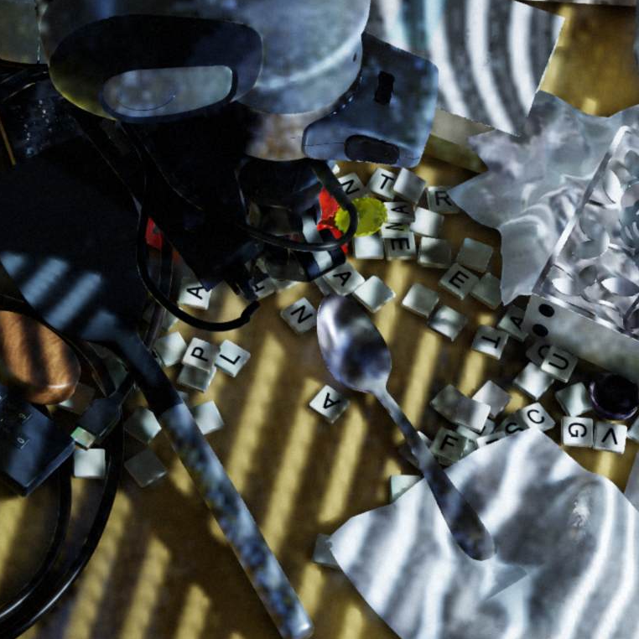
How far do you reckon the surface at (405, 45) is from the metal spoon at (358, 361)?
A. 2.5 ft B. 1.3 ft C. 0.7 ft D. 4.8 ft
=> C
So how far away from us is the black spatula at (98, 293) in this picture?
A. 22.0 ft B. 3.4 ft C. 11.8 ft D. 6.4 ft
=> D
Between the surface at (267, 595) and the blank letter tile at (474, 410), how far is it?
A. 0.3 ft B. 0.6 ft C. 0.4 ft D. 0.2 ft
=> B
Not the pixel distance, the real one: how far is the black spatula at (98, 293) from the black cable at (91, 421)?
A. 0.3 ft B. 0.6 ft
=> A
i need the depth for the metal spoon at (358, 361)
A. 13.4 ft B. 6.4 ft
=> B
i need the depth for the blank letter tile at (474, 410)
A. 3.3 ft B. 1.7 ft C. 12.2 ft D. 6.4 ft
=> D
